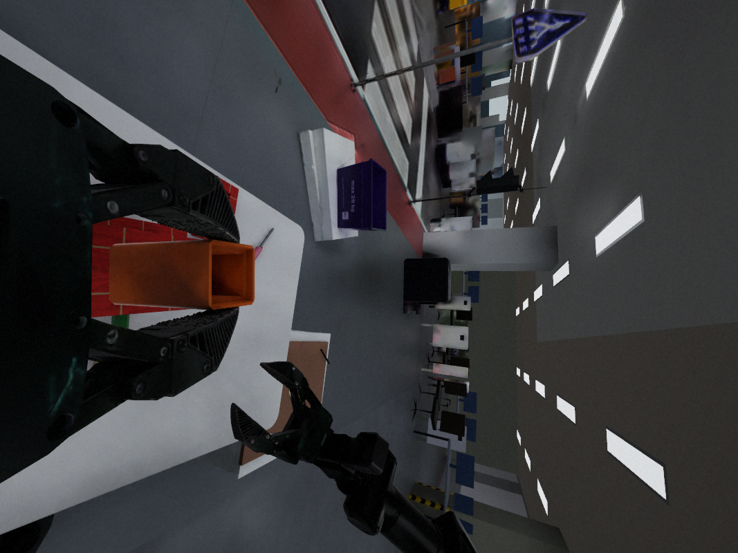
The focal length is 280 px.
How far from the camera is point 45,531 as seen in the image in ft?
2.086

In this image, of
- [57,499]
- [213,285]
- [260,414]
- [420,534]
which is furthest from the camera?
[260,414]

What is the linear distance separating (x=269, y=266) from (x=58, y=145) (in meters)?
0.726

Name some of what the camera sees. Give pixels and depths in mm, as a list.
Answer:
- liner (181, 273): 159 mm

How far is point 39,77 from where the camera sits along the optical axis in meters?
0.321

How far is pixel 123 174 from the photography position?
8.9 centimetres

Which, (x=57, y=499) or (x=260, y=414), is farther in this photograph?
(x=260, y=414)

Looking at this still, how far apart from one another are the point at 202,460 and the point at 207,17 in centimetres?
216.3

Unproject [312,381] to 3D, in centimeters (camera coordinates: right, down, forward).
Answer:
(-36.3, 59.0, 155.3)

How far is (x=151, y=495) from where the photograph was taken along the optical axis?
115.1 cm

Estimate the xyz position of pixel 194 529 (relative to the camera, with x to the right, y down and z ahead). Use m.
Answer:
(-0.934, 1.295, 1.354)

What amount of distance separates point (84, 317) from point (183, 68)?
179.8 centimetres

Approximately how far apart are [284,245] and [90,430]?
0.553m

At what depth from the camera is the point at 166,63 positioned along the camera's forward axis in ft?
3.907

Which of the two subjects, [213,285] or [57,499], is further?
[57,499]

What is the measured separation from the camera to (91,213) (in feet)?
0.200

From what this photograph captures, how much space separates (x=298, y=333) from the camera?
1448 millimetres

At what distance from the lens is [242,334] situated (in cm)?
65.8
